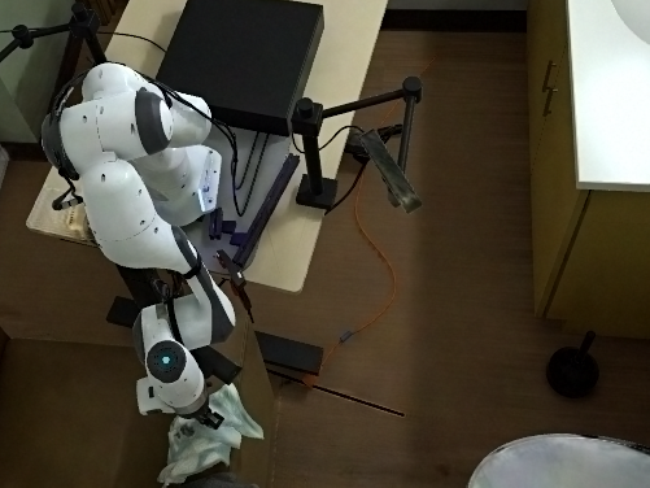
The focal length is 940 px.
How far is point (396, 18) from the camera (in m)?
3.29
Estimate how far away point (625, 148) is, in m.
1.99
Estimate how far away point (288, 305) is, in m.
2.85
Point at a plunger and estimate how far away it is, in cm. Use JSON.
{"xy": [565, 377], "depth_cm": 253.9}
